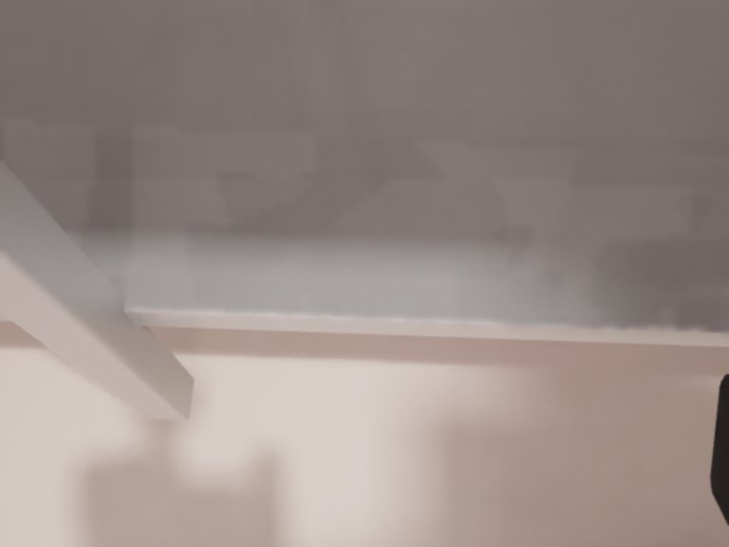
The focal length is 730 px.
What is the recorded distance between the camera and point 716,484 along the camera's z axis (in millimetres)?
83

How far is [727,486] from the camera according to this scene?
8.1cm

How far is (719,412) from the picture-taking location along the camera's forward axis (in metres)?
0.08

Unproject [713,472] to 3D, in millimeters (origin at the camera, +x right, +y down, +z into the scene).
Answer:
(40, 23, 84)

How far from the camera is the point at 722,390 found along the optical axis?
3.23 inches

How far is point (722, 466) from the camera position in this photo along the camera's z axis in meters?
0.08

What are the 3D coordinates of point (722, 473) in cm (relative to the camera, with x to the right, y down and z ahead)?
(4.0, 2.2, 8.2)

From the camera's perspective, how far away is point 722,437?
8.2 cm

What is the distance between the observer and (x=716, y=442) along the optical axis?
83 mm

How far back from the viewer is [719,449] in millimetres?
83

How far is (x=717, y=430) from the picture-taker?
83 millimetres

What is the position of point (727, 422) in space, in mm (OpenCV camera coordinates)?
(40, 16, 81)
